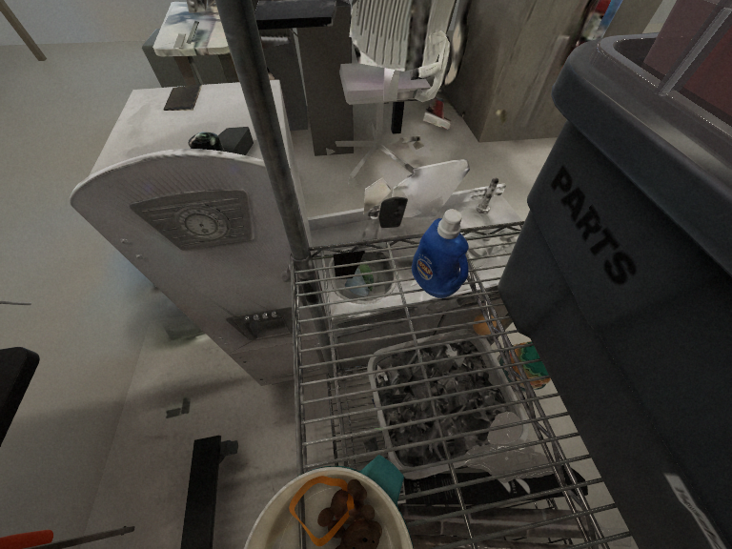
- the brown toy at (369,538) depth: 23.5 centimetres
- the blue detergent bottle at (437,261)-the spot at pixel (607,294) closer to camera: The spot at pixel (607,294)
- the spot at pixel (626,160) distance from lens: 16.2 centimetres
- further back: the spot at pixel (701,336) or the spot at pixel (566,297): The spot at pixel (566,297)
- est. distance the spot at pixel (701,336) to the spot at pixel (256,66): 33.4 centimetres
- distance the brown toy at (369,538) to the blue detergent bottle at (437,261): 26.4 centimetres
